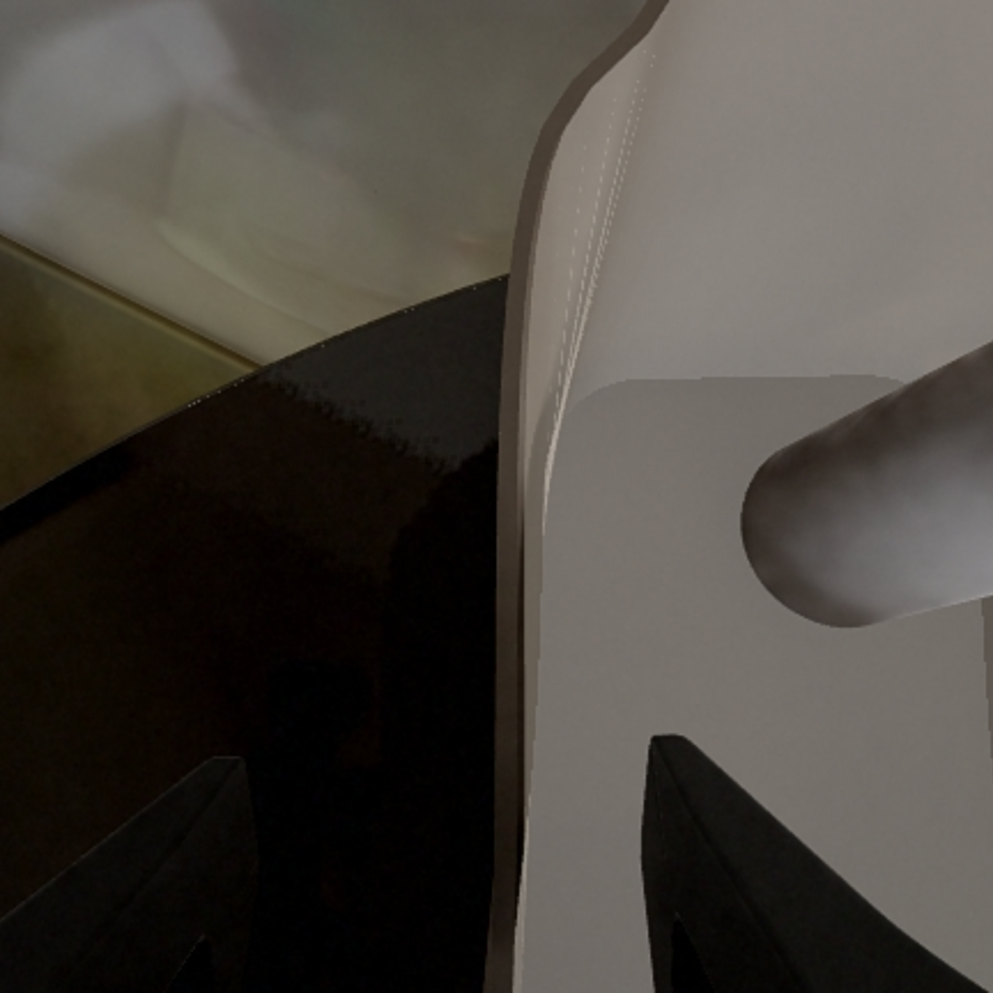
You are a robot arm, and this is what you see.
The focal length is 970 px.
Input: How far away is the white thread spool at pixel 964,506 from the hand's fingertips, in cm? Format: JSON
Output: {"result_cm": 10.6}
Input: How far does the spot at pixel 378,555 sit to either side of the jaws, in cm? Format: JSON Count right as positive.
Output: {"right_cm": -2.2}
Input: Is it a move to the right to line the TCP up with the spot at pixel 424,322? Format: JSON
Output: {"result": false}
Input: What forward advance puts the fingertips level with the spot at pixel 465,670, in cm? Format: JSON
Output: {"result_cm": 11.1}
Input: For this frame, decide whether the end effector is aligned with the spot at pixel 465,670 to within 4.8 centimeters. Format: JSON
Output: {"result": false}
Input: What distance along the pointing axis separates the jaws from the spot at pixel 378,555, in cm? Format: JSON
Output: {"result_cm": 12.4}
